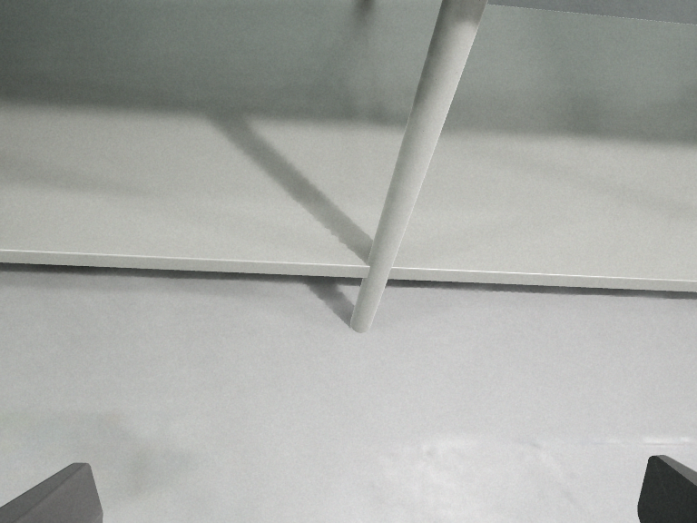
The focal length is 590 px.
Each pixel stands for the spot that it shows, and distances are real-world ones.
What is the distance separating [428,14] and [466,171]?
41.7cm

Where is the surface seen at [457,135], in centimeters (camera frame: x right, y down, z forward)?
(19.4, -22.3, 103.7)

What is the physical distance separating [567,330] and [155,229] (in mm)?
765

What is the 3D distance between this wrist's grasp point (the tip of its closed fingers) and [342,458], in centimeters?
87.7

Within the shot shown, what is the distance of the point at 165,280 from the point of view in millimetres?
1065

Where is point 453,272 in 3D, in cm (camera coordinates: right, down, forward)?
(16.0, 1.7, 89.3)

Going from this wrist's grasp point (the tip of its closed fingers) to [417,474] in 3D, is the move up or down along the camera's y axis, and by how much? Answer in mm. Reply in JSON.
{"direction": "down", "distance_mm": 301}

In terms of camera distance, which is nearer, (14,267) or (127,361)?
(127,361)

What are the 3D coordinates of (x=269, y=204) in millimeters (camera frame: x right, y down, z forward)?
(-122, -88, 910)

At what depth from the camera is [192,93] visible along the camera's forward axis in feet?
3.321

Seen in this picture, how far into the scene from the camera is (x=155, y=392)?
958mm

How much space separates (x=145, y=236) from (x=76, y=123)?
0.829 ft

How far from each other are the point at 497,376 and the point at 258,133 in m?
0.597

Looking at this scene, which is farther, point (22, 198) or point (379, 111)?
point (379, 111)

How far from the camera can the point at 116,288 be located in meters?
1.045

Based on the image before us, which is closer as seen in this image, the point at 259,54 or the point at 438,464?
the point at 438,464

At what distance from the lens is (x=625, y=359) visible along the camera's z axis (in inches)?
43.15

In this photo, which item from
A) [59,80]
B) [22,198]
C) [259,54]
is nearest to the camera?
[22,198]

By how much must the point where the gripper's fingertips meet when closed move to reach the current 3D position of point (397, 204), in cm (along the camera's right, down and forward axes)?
(5.8, -11.1, 62.3)

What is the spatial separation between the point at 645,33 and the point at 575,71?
9.46 inches

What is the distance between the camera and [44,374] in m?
0.951

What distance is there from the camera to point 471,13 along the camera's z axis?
1.636 feet

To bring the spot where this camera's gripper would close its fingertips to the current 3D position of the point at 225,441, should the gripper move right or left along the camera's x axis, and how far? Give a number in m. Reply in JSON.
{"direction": "left", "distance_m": 0.199}

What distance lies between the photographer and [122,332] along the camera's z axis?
1004 millimetres

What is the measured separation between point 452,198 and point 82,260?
57.5 cm

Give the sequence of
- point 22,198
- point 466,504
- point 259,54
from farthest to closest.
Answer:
point 259,54
point 466,504
point 22,198

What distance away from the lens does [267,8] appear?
115.6 centimetres
